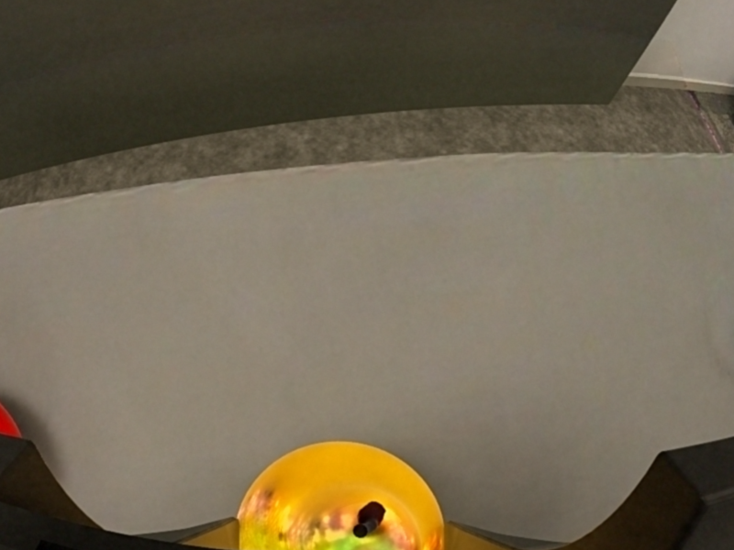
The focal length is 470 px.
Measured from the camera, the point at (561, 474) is 22.0 cm away.
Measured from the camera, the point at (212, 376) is 23.0 cm away.
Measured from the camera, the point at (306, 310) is 24.5 cm away.
